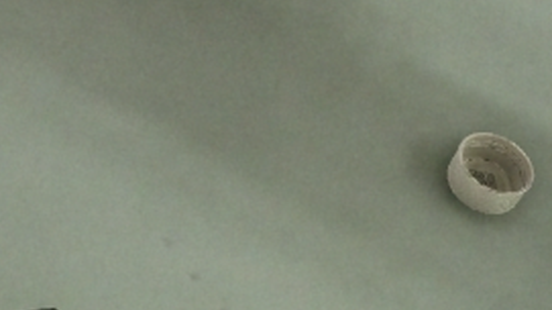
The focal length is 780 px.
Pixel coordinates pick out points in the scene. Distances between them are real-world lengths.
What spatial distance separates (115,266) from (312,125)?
0.10 metres

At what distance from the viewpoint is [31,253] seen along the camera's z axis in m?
0.24

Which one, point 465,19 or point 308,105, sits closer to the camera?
point 308,105

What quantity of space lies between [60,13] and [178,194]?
0.10 metres

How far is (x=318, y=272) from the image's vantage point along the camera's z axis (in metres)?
0.26

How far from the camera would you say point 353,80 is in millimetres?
324

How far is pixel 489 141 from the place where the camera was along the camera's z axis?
30.0 centimetres

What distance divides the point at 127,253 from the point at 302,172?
7.3 cm

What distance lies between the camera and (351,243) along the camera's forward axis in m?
0.27

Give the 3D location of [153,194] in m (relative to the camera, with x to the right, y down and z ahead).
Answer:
(-0.042, 0.014, 0.267)

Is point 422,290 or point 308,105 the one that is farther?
point 308,105

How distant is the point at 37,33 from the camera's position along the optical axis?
11.98 inches

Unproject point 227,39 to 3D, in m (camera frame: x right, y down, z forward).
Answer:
(-0.020, -0.048, 0.324)

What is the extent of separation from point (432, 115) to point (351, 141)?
0.04 m

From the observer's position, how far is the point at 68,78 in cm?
29.3

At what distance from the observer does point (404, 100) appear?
32.3 cm
